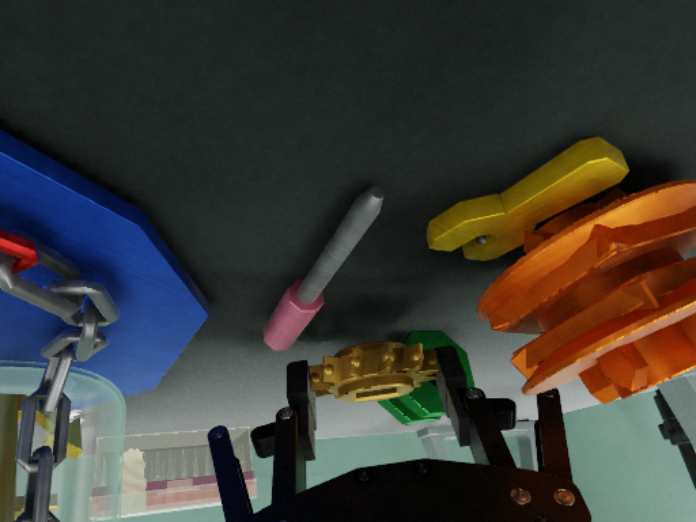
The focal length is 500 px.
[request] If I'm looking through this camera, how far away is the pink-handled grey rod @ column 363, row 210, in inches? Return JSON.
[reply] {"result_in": 4.4}
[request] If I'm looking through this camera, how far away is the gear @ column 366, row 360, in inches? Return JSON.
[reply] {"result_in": 6.7}
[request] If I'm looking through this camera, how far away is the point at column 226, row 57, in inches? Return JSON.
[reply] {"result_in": 3.0}
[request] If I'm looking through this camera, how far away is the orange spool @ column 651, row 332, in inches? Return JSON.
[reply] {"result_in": 4.5}
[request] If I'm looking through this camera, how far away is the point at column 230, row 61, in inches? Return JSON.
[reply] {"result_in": 3.0}
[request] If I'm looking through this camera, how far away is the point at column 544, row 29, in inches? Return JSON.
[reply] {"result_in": 3.2}
